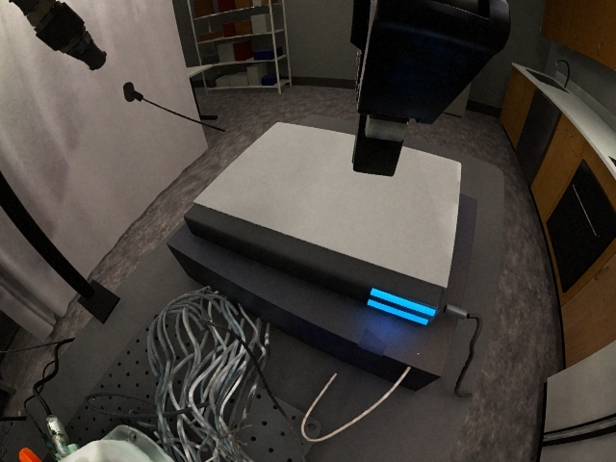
What's the z-distance of the spot at pixel <43, 196> from the camera?
Answer: 46.3 inches
Depth of the light grey rectangular panel located at <300, 173> from the viewer?
Answer: 15.3 inches
Can you tell how far the spot at pixel <466, 230> is from the camera?
Answer: 14.1 inches
Which of the spot at pixel <508, 335> and the spot at pixel <362, 221> is the camera farther from?
Answer: the spot at pixel <508, 335>
How far is the spot at pixel <276, 286> to the spot at pixel <508, 335>?
Answer: 60.8 inches
